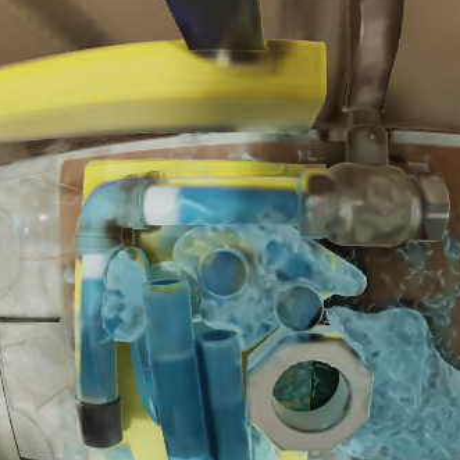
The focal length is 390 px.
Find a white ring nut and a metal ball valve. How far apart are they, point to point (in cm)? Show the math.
White ring nut: pixel (293, 346), depth ≈ 16.5 cm
Metal ball valve: pixel (391, 204), depth ≈ 15.1 cm
Offset in the image plane ≈ 7.1 cm
Depth offset = 16.5 − 15.1 = 1.4 cm
Straight-line distance = √(offset in the image plane² + depth offset²) = √(7.1² + 1.4²) = 7.2 cm
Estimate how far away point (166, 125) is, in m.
0.071
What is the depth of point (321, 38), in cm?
17.8
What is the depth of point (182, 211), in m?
0.163
